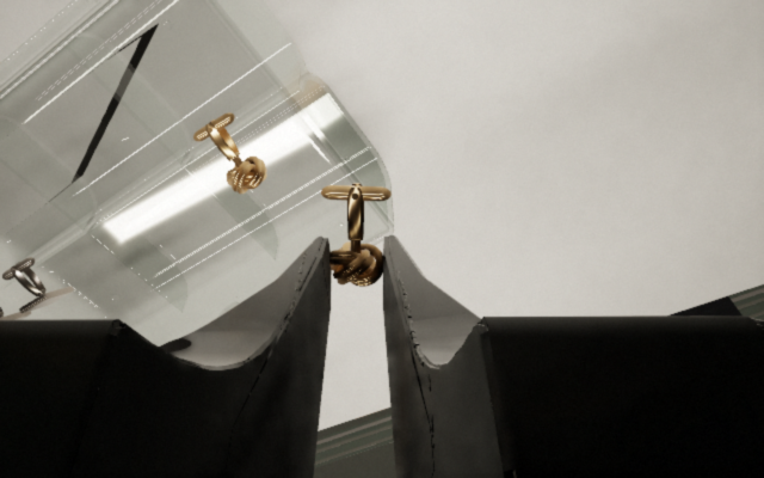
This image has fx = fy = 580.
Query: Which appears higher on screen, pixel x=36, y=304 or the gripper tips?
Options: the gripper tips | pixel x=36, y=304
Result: the gripper tips
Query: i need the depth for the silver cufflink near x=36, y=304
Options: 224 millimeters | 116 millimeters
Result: 224 millimeters
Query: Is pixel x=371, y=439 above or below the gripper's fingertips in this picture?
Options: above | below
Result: below
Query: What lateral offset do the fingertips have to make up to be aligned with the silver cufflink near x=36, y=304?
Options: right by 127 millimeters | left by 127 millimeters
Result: left by 127 millimeters
